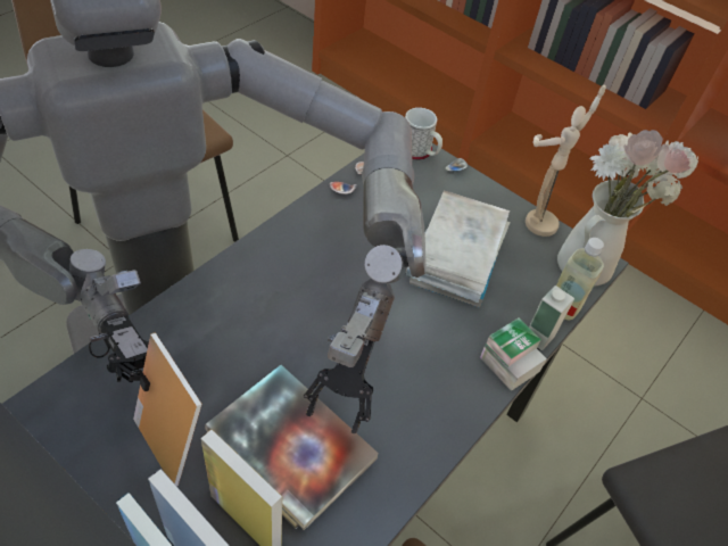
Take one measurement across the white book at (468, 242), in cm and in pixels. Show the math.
Actual size ≈ 15.3 cm
Edge pixels: (427, 229), (496, 251)
Size in pixels = √((496 - 427)² + (251 - 229)²) = 72 px
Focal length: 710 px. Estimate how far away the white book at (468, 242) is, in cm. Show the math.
Distance from the camera = focal length · actual size / size in pixels = 710 · 15.3 / 72 = 150.9 cm
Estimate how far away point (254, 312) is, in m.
1.434
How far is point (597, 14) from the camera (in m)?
2.293
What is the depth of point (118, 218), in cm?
134.2
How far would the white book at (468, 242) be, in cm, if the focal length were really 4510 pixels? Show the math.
Distance from the camera = focal length · actual size / size in pixels = 4510 · 15.3 / 72 = 958.4 cm
